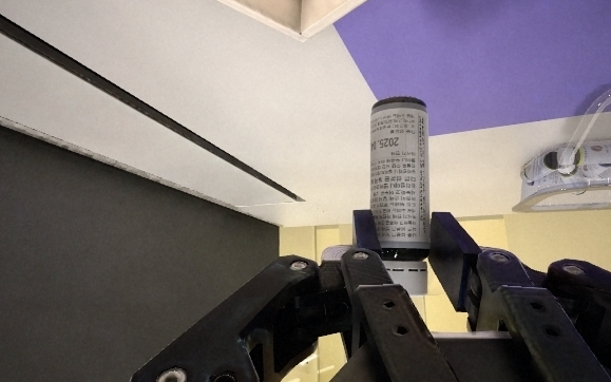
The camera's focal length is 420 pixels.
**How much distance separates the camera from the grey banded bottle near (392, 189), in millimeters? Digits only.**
159

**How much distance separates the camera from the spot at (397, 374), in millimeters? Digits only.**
72

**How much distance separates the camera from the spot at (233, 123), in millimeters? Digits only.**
443

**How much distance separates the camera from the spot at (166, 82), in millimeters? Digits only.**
356

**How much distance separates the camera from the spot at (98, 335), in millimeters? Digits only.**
542

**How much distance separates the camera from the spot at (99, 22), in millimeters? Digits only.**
277

